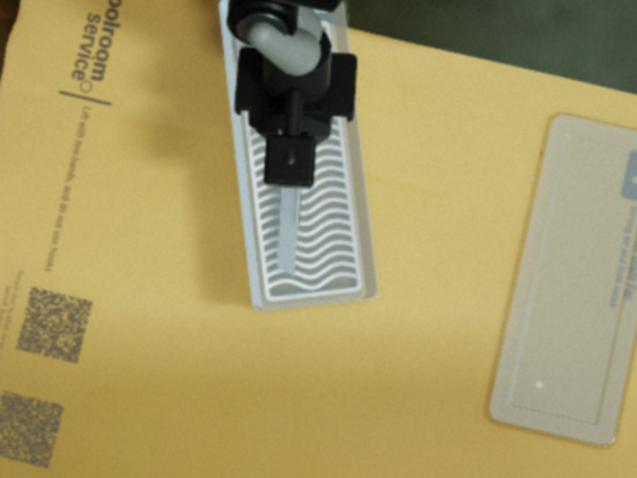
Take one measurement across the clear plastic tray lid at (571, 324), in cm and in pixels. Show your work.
Actual size ≈ 28.8 cm
Edge pixels: (547, 437), (616, 124)
Size in pixels = √((616 − 547)² + (437 − 124)²) = 321 px
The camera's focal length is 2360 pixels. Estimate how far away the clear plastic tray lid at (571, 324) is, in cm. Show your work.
Depth = focal length × actual size ÷ size in pixels = 2360 × 28.8 ÷ 321 = 211.7 cm
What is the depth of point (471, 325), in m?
2.11
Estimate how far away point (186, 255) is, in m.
2.11
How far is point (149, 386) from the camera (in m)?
2.09
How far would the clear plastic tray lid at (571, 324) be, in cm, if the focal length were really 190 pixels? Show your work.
Depth = focal length × actual size ÷ size in pixels = 190 × 28.8 ÷ 321 = 17.0 cm
